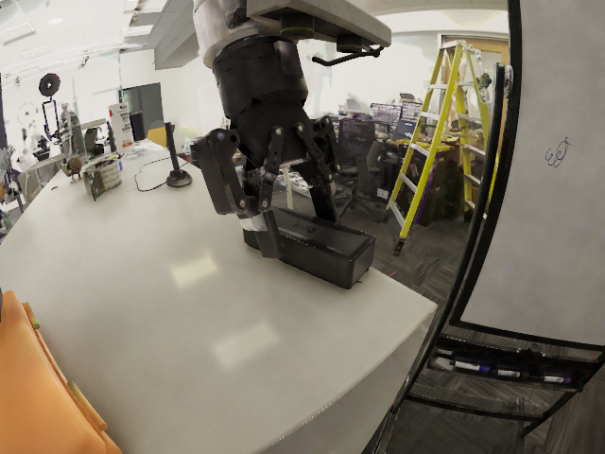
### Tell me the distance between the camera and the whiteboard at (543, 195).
~0.390 metres

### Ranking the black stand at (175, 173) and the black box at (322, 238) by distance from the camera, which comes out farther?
the black stand

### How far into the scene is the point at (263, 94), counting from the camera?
~0.176 metres

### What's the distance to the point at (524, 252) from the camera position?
~0.453 metres

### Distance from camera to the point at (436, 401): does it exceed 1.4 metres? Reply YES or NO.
NO

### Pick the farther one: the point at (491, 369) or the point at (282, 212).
the point at (491, 369)

